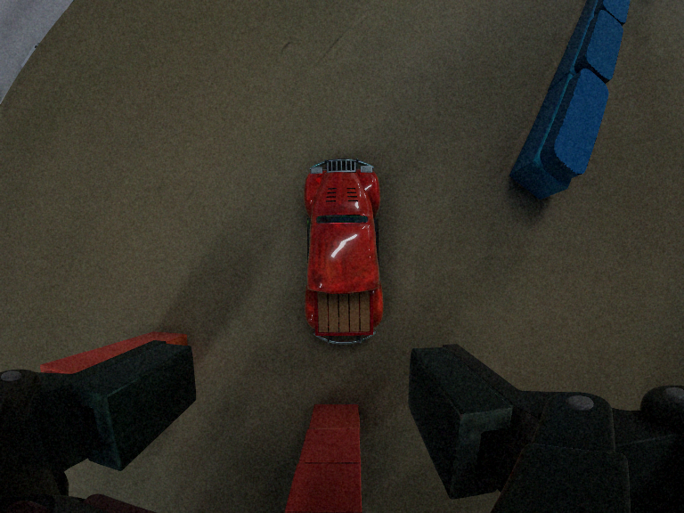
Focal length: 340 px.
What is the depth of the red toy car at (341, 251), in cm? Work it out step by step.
Actual size ≈ 4.1 cm
Endpoints: (307, 251), (378, 251)
Size in the image = 378 − 307 = 71 px
Distance = focal length × actual size / size in the image = 340 × 4.1 / 71 = 19.6 cm
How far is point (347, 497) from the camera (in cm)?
11.6
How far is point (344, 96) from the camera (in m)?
0.232
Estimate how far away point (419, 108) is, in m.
0.231
